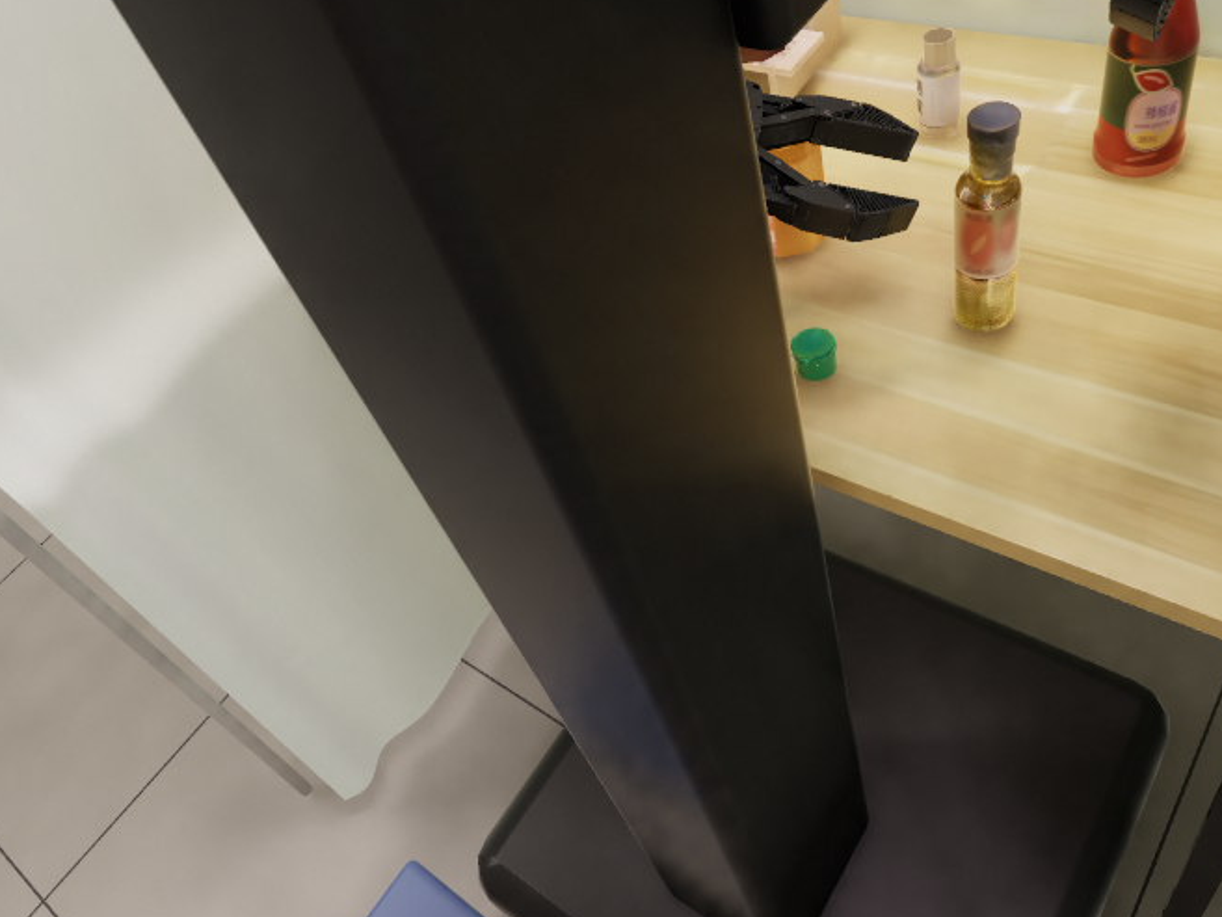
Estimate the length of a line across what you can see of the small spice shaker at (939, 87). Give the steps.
Real size ≈ 9.8 cm
Endpoints: (939, 27), (939, 139)
Size in pixels = 139 − 27 = 112 px
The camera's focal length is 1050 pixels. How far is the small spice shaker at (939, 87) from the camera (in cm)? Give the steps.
Depth = focal length × real size / size in pixels = 1050 × 9.8 / 112 = 91.9 cm
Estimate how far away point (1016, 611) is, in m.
1.422
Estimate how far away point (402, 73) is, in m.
0.306
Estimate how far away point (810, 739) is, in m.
0.830
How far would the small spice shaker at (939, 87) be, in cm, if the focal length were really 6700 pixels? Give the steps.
Depth = focal length × real size / size in pixels = 6700 × 9.8 / 112 = 586.2 cm
